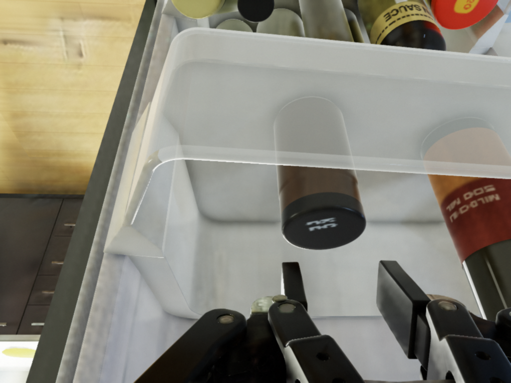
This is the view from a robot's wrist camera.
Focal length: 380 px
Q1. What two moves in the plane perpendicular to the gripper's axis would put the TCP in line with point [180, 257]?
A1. It's 90 millimetres left and 32 millimetres down.

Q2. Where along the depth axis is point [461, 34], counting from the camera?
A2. It's about 447 millimetres away.

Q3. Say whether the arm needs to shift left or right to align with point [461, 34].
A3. I'd say right.

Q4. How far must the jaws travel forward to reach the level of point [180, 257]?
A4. 109 millimetres.

